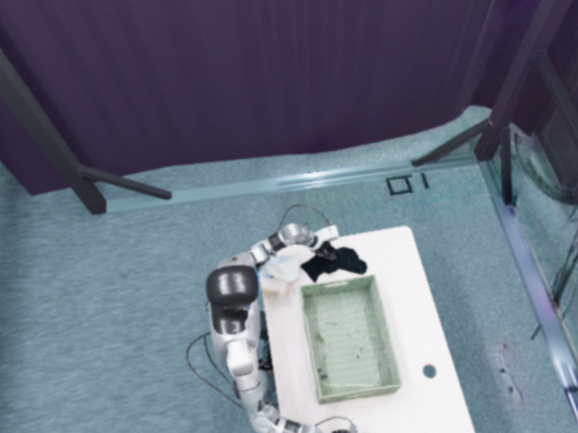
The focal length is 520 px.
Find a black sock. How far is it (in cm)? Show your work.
Position in the image: (343, 257)
Edge pixels: (320, 261), (359, 259)
Apparent span = sqrt((359 - 320)^2 + (261 - 259)^2) = 39 px
Real span: about 14.5 cm
Depth = focal length * real span / apparent span = 520 * 14.5 / 39 = 193.3 cm
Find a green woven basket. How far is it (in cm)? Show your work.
Position in the image: (333, 338)
Edge pixels: (308, 346), (389, 332)
Apparent span = sqrt((389 - 308)^2 + (346 - 332)^2) = 82 px
Real span: about 27.1 cm
Depth = focal length * real span / apparent span = 520 * 27.1 / 82 = 171.9 cm
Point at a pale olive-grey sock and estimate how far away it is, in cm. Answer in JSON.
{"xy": [287, 275], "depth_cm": 189.0}
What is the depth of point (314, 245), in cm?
179.9
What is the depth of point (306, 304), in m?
1.85
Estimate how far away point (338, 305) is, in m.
1.84
